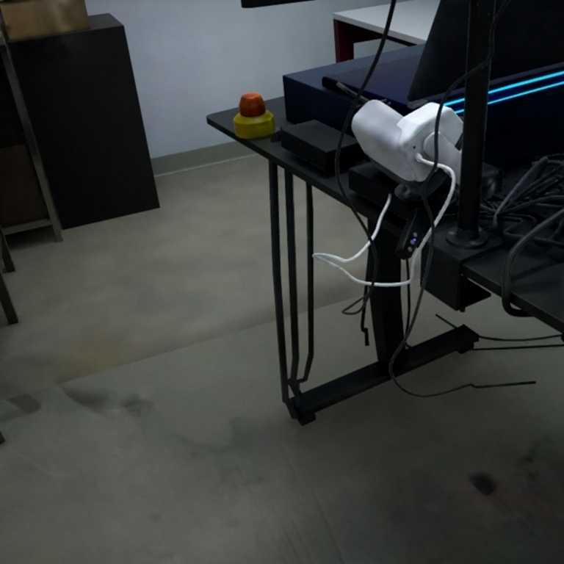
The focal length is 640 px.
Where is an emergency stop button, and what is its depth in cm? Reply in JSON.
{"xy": [253, 126], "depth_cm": 130.6}
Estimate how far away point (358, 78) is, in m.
1.19
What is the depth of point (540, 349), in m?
1.89
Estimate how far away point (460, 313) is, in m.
2.08
